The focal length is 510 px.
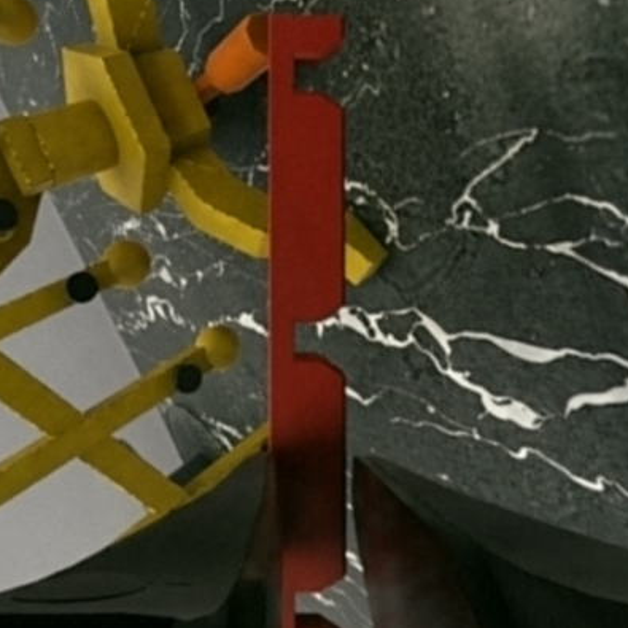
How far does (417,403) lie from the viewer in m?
0.227

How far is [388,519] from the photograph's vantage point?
0.244ft

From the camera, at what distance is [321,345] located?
0.261 meters

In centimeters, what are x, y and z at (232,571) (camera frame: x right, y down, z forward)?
(-0.6, 1.9, 4.0)

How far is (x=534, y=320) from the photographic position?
16.1 cm

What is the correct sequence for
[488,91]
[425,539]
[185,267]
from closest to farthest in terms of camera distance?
[425,539] < [488,91] < [185,267]

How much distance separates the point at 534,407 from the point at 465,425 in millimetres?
36

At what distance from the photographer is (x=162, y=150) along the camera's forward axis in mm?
165

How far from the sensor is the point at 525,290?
0.518 ft

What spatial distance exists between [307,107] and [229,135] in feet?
0.478

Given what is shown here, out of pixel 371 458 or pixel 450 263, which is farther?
pixel 450 263

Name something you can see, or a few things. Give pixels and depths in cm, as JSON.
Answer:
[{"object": "yellow toy stand", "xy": [107, 115], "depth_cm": 16.8}, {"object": "red notched link", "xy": [310, 530], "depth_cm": 10.4}]

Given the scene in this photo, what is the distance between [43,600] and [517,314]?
6.14 inches

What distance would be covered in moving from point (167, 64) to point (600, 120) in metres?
0.136

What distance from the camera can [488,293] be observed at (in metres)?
0.168

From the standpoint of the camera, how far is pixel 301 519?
0.104m

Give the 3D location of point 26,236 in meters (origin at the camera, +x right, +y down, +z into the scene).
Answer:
(-0.106, -0.029, 0.175)

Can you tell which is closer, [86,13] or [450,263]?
[450,263]
